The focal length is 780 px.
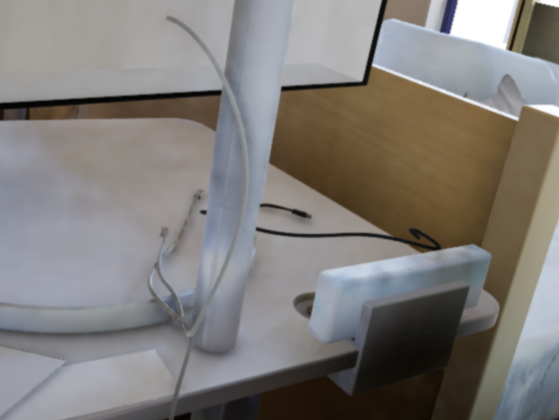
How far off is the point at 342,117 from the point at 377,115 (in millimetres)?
78

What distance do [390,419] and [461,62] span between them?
978 mm

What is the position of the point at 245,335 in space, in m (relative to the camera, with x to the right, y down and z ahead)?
(-0.032, 0.117, 0.727)

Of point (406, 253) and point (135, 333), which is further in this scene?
point (406, 253)

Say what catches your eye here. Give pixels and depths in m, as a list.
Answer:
- short cable (166, 230): 0.900 m
- power strip (389, 327): 0.747 m
- envelope (82, 383): 0.610 m
- black cable (433, 241): 0.853 m

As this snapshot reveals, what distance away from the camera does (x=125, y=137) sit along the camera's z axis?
1227mm

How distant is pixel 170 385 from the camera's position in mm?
628

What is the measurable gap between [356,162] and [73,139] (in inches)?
16.99

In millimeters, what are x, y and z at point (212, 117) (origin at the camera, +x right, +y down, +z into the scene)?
(-129, -179, 1494)

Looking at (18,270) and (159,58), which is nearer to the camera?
(159,58)

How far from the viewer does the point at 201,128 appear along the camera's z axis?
4.430 feet

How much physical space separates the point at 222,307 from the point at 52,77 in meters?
0.237

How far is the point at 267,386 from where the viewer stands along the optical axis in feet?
2.228

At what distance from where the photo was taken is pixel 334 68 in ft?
2.755

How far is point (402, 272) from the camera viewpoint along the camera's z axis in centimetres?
75.1

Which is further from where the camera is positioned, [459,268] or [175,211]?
[175,211]

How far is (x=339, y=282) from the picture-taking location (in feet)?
2.312

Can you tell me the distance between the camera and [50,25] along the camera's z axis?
0.567m
